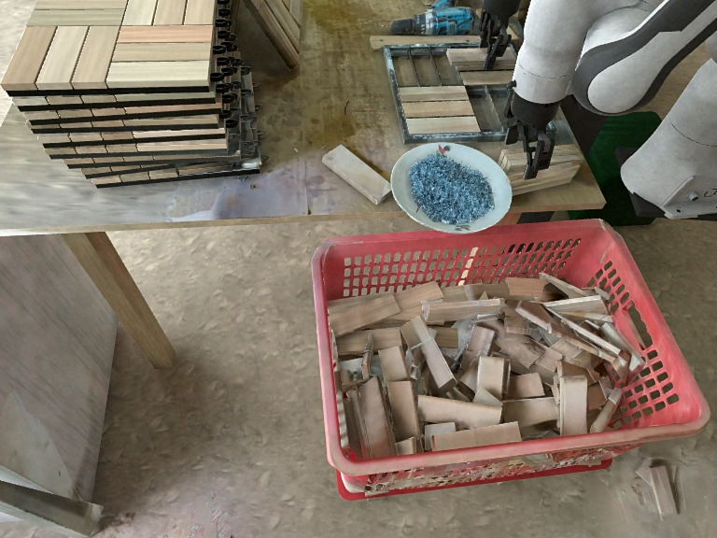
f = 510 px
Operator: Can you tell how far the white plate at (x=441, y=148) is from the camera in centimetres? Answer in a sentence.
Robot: The distance from the camera to the white plate at (x=441, y=148) is 96.5cm.
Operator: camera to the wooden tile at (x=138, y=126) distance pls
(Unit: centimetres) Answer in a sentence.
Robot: Along the camera's viewing axis, the wooden tile at (x=138, y=126) is 81.5cm out.
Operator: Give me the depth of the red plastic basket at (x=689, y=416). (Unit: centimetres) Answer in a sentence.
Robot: As far as I can tell, the red plastic basket at (x=689, y=416) is 82.3cm from the camera.
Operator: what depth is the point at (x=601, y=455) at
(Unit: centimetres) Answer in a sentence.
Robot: From the lens, the point at (x=601, y=455) is about 97.9cm away.
